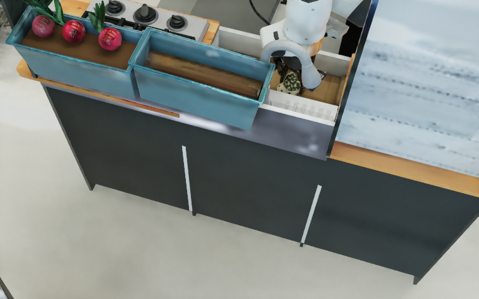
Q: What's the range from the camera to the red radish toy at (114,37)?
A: 108.4 cm.
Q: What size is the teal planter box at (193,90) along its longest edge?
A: 26.3 cm.
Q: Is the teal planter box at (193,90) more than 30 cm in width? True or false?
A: False.
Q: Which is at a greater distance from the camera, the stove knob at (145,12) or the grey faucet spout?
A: The stove knob.
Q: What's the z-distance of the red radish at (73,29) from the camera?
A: 109.4 cm.
